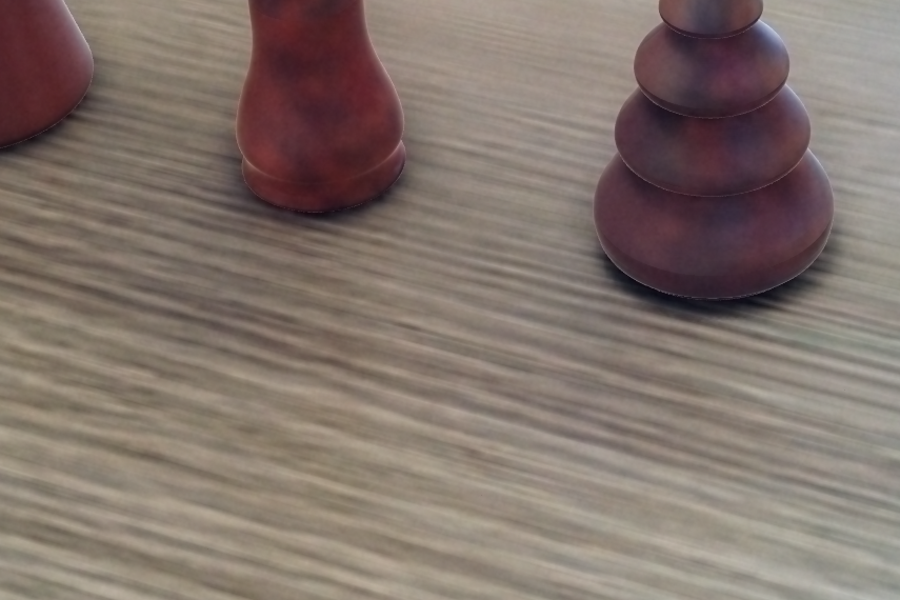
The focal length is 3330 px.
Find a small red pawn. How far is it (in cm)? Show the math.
Location: (316, 94)
Edge pixels: (238, 106), (400, 106)
Size in pixels = 400 - 238 = 162 px
Actual size ≈ 2.4 cm
Distance from the camera = focal length * actual size / size in pixels = 3330 * 2.4 / 162 = 49.3 cm
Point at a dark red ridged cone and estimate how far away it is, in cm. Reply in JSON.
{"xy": [724, 144], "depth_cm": 45.9}
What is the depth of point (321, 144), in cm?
48.6
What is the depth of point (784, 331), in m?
0.47
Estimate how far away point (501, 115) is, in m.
0.51
